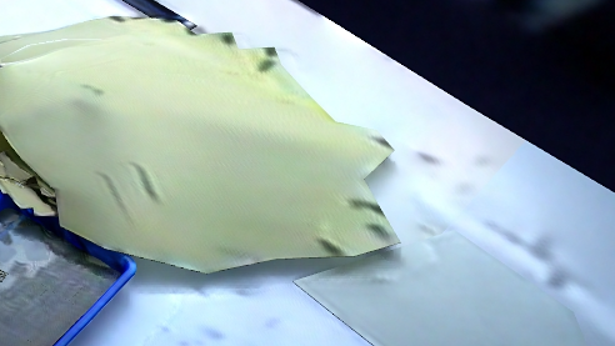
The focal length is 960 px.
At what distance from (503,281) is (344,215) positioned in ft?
0.869

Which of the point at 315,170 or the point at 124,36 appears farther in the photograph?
the point at 124,36

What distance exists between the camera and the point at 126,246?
4.047 feet

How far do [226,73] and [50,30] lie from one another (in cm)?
30.9

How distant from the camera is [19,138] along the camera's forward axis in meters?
1.284

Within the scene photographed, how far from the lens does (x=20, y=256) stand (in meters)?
1.204

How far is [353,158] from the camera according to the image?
5.051ft

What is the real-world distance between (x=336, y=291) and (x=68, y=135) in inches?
16.94

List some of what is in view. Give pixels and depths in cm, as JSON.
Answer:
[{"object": "pale sheet", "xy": [463, 324], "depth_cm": 136.9}]

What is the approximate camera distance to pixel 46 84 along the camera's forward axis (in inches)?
53.66

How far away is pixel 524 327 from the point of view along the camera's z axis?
1401mm

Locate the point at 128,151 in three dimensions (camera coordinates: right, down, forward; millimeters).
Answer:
(-249, -29, 1320)

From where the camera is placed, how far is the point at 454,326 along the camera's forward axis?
1.360 m

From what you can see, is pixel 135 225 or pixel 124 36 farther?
pixel 124 36

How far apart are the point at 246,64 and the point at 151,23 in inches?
7.55

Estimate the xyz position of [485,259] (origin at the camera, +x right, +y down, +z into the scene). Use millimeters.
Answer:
(275, 133, 1493)

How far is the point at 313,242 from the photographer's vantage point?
135.9 cm

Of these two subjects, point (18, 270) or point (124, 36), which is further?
point (124, 36)
